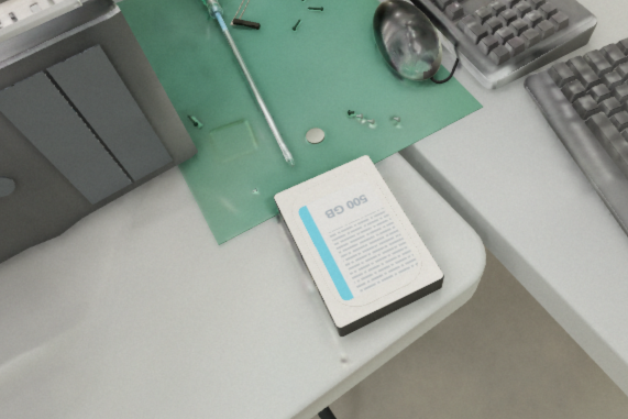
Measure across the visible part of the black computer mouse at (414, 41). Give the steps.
Real span ≈ 6.7 cm
Endpoints: (386, 62), (434, 27)
Apparent span = sqrt((434 - 386)^2 + (62 - 27)^2) = 59 px
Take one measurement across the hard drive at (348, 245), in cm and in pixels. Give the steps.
Real span ≈ 10.0 cm
Endpoints: (305, 267), (406, 217)
Apparent span = sqrt((406 - 305)^2 + (267 - 217)^2) = 113 px
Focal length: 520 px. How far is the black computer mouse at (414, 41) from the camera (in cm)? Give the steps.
Depth = focal length * real span / apparent span = 520 * 6.7 / 59 = 59.1 cm
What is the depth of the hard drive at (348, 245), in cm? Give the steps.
Depth = focal length * real span / apparent span = 520 * 10.0 / 113 = 46.0 cm
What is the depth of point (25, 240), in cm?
48.9
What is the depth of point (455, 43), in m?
0.574
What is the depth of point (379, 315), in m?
0.434
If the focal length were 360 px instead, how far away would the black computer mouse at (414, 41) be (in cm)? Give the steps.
Depth = focal length * real span / apparent span = 360 * 6.7 / 59 = 40.9 cm
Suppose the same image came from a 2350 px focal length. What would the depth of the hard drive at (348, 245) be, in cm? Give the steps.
Depth = focal length * real span / apparent span = 2350 * 10.0 / 113 = 208.0 cm
